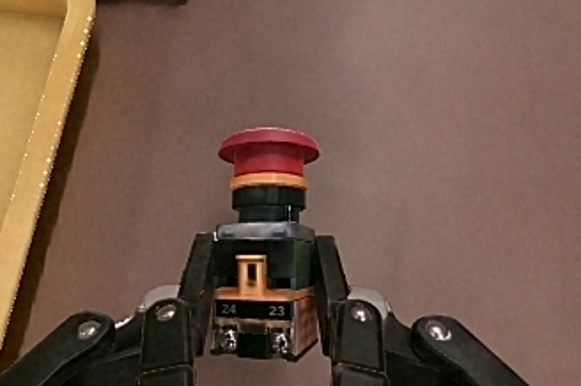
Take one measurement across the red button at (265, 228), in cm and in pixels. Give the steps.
True size ≈ 7.3 cm
Endpoints: (264, 359), (266, 127)
Size in pixels = √((266 − 264)² + (359 − 127)²) = 232 px
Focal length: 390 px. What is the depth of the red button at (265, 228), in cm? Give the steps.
Depth = focal length × true size / size in pixels = 390 × 7.3 / 232 = 12.3 cm
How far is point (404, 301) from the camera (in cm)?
20.5
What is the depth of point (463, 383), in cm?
8.6
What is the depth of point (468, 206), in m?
0.218
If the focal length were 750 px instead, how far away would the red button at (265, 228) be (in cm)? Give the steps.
Depth = focal length × true size / size in pixels = 750 × 7.3 / 232 = 23.6 cm
